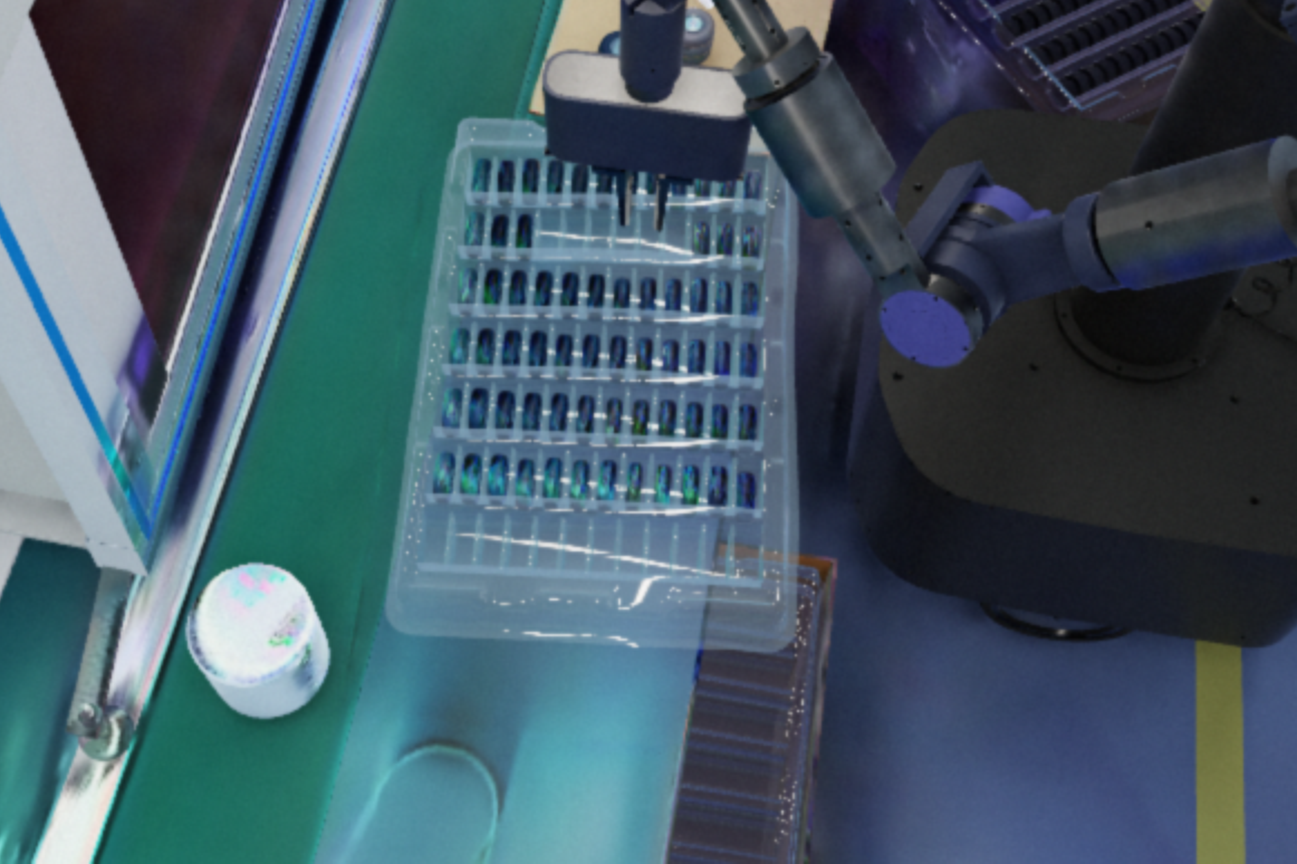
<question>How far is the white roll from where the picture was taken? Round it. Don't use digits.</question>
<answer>One hundred twenty-three centimetres</answer>
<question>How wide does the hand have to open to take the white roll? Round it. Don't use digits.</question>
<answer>Ten centimetres</answer>
